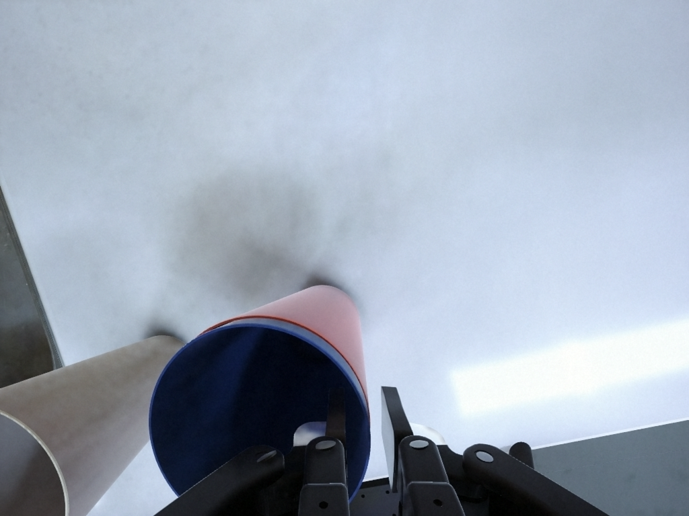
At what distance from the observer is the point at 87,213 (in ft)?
1.07

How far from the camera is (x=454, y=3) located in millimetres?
275

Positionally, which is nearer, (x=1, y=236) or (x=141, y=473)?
(x=141, y=473)

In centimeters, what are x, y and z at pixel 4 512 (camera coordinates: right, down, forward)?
(-19.4, 14.5, 21.5)

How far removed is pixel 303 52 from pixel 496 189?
0.596 ft

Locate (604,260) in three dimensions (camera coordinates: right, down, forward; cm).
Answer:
(19.5, 0.2, 28.3)

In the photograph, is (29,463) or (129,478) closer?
(29,463)

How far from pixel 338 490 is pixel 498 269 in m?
0.24

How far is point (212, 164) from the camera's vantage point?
1.014ft

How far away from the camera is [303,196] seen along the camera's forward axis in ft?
1.00

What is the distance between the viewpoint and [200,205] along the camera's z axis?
314 millimetres

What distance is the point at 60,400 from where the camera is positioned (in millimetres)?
198

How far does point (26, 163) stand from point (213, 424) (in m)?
0.30

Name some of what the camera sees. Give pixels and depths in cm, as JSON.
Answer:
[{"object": "red cup", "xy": [328, 310], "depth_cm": 20.4}]

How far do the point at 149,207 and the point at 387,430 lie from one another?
0.28 metres

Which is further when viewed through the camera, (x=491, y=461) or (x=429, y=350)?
(x=429, y=350)

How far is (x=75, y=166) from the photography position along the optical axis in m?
0.32

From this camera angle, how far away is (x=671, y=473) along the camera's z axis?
113.1cm
